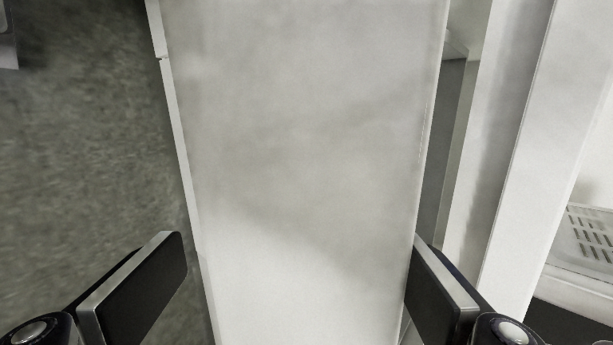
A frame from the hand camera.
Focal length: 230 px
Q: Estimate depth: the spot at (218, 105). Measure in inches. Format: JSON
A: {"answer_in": 4.8}
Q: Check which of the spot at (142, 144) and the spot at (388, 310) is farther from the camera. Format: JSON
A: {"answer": "spot at (142, 144)"}
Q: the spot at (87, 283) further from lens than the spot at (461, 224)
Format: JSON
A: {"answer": true}
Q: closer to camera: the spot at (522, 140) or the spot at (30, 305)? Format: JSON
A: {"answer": "spot at (522, 140)"}
